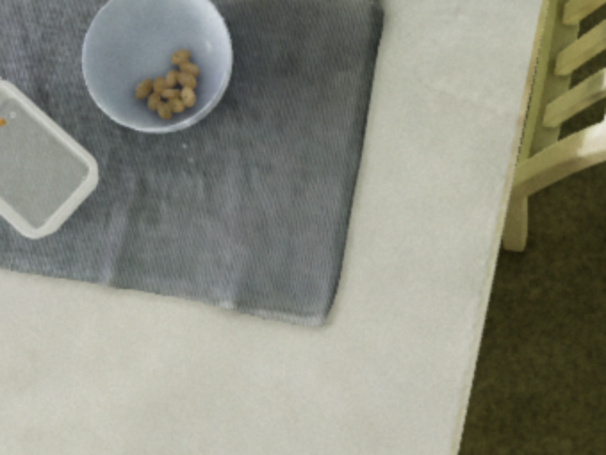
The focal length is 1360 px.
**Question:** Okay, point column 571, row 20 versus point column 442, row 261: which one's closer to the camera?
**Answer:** Of point column 571, row 20 and point column 442, row 261, nearest the camera position is point column 442, row 261.

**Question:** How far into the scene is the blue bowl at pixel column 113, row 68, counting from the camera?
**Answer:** The blue bowl at pixel column 113, row 68 is at a depth of 1.39 metres.

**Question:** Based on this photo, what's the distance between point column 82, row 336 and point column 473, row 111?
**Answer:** The estimated distance from point column 473, row 111 to point column 82, row 336 is 0.45 metres.

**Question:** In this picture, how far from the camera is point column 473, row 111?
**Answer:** From the lens, point column 473, row 111 is about 1.36 metres away.

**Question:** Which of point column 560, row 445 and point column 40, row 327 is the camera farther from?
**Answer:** Of the two, point column 560, row 445 and point column 40, row 327, the farther is point column 560, row 445.

